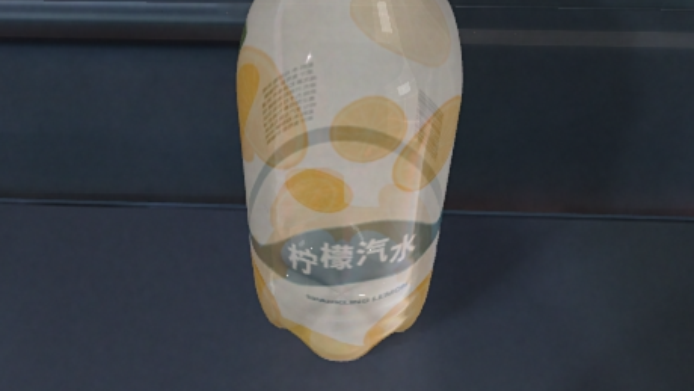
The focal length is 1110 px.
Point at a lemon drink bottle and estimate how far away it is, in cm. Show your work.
Pixel: (373, 70)
Edges: (238, 107), (460, 107)
Size in the image = 460 − 238 = 222 px
True size ≈ 6.4 cm
Depth = focal length × true size / size in the image = 1110 × 6.4 / 222 = 32.0 cm
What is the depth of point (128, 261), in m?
0.45
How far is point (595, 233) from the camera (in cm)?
45.5
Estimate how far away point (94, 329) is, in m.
0.43
